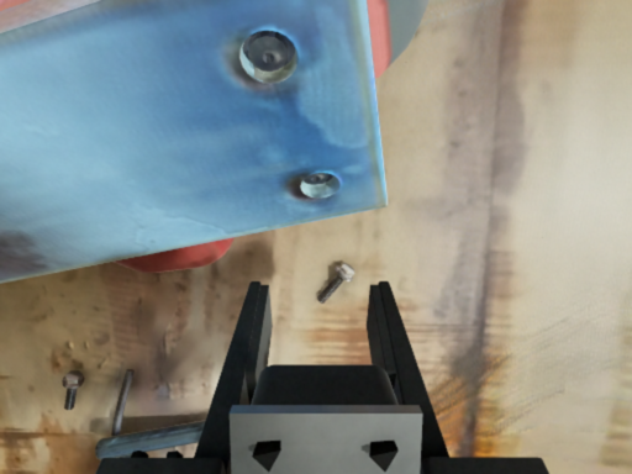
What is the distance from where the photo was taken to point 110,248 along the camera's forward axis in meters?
0.14

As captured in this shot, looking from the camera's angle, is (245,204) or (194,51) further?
(245,204)

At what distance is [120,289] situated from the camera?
246mm

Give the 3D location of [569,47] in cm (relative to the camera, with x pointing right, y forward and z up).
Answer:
(13.3, 20.7, 9.9)

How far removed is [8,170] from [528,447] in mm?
304

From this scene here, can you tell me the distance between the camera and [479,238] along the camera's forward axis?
22.9cm

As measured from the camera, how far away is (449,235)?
0.23 m

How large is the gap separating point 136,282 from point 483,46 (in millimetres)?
241

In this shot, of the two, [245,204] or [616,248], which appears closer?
[245,204]

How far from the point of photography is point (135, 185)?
0.366 feet

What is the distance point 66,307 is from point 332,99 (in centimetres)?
24.0

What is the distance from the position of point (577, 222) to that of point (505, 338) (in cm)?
7.9

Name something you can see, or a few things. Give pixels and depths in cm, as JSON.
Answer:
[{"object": "flange bolt", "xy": [78, 379], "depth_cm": 25.1}]

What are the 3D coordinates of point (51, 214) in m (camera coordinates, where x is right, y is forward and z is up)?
(-0.080, 0.119, 0.007)

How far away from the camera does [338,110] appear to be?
3.71 inches

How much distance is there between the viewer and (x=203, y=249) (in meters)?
0.18

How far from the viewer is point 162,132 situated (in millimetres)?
96

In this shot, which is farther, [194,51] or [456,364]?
[456,364]
